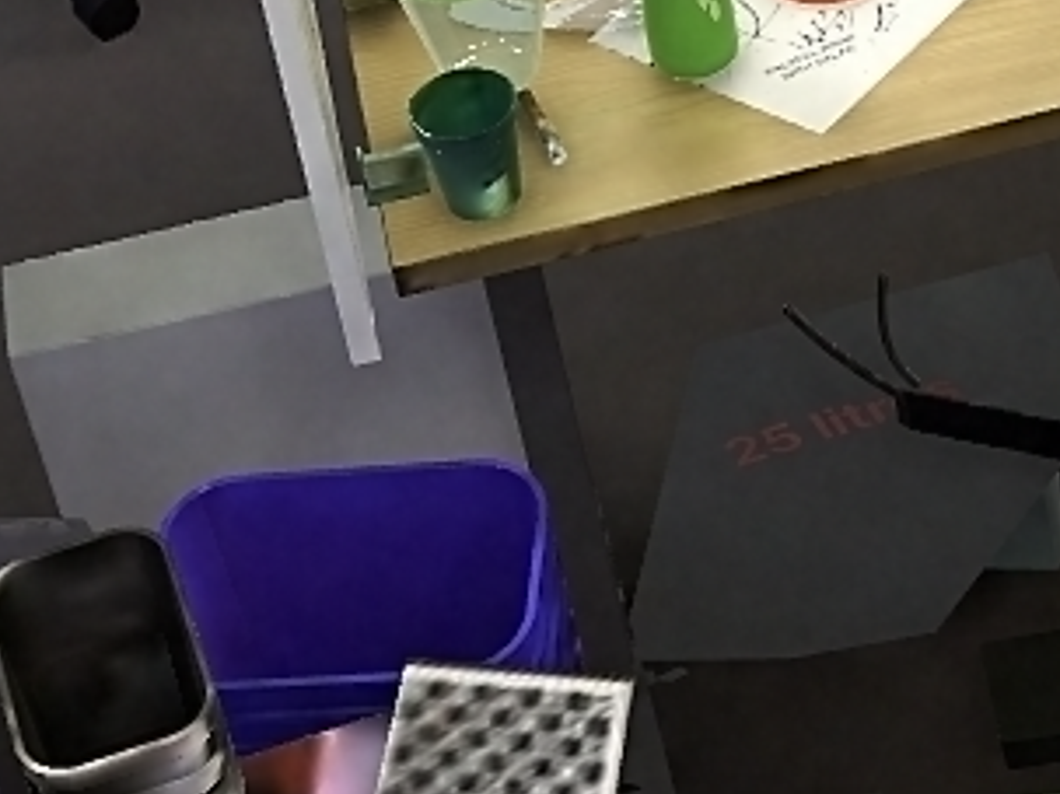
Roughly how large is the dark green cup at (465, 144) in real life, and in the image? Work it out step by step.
Physical size: about 10.4 cm
Edge pixels: (461, 70), (470, 219)
Size in the image = sqrt((470 - 461)^2 + (219 - 70)^2) = 149 px
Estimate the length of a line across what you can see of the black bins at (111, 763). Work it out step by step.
Physical size: about 12.5 cm
Edge pixels: (28, 789), (226, 728)
Size in the image = sqrt((226 - 28)^2 + (789 - 728)^2) = 207 px
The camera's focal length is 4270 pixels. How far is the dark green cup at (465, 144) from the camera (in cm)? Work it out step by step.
Distance from the camera = focal length * physical size / size in the image = 4270 * 10.4 / 149 = 298.0 cm
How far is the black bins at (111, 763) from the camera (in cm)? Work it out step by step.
Distance from the camera = focal length * physical size / size in the image = 4270 * 12.5 / 207 = 257.9 cm
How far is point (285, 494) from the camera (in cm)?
307.0
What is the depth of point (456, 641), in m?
3.13
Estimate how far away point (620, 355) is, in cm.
394.5
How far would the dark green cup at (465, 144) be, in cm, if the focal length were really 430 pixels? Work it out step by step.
Distance from the camera = focal length * physical size / size in the image = 430 * 10.4 / 149 = 30.0 cm
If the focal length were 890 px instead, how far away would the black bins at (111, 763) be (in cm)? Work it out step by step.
Distance from the camera = focal length * physical size / size in the image = 890 * 12.5 / 207 = 53.7 cm
